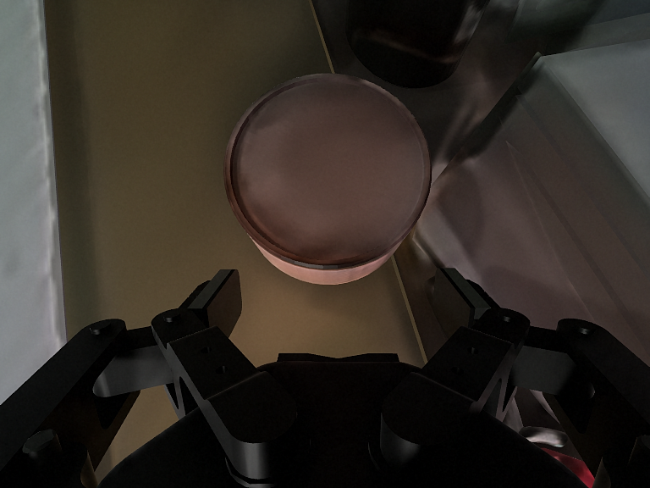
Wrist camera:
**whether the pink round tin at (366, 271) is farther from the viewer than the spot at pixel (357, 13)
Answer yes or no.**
no

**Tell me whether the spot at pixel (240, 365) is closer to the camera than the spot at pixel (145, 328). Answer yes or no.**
yes

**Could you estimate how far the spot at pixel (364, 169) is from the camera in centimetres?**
The spot at pixel (364, 169) sits 13.8 cm from the camera.

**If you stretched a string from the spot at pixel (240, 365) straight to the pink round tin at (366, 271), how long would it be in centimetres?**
The straight-line distance between the spot at pixel (240, 365) and the pink round tin at (366, 271) is 8.9 cm.

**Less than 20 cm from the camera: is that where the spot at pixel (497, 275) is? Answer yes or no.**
yes

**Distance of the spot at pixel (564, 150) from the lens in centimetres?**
The camera sees the spot at pixel (564, 150) at a depth of 11.4 cm.

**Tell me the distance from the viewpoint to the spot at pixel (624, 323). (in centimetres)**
Seen from the camera, the spot at pixel (624, 323) lies at a depth of 11.8 cm.

